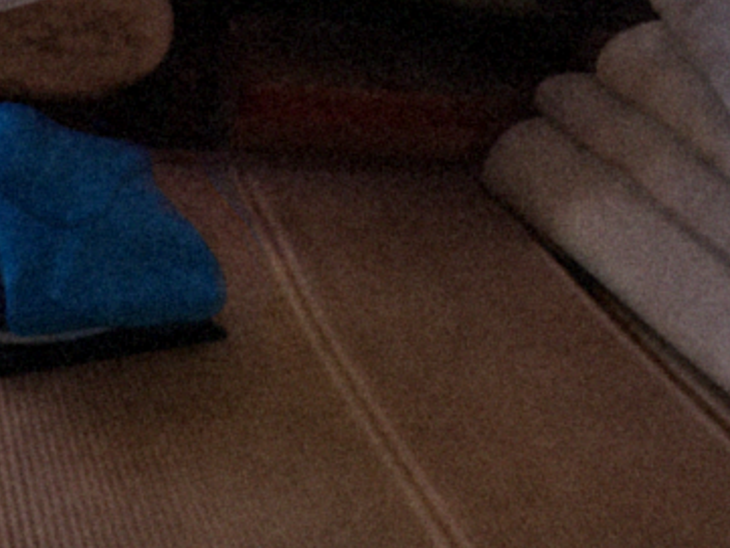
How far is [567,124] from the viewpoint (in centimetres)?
122.9

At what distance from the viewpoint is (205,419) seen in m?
0.761

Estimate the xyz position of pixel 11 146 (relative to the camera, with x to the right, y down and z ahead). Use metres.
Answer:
(-0.328, -0.118, 0.792)

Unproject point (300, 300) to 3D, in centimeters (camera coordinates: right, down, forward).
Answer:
(-7.0, 2.7, 94.5)

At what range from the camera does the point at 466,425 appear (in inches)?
33.82

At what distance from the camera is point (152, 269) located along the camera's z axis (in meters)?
0.790

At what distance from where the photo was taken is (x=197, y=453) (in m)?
0.727

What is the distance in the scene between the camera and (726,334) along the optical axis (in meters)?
1.016

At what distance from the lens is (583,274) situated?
3.823 ft

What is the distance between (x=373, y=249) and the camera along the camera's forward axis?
107.1 cm

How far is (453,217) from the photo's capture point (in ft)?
3.925

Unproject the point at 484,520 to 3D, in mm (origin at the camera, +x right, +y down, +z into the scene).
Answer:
(92, 198, 768)
